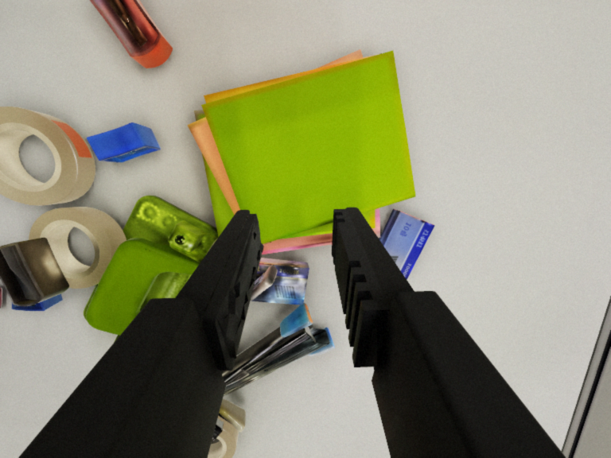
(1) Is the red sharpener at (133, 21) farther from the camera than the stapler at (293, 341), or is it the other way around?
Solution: The stapler is the farther one.
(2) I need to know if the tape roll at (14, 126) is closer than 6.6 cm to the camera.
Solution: No
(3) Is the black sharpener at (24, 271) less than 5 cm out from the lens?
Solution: No
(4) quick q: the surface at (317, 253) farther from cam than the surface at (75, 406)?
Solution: Yes
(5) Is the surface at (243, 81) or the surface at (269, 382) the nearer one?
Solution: The surface at (243, 81), I think.
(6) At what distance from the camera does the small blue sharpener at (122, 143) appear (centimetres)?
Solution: 11.6 cm.
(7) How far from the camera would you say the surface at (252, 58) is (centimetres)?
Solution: 12.8 cm, roughly.
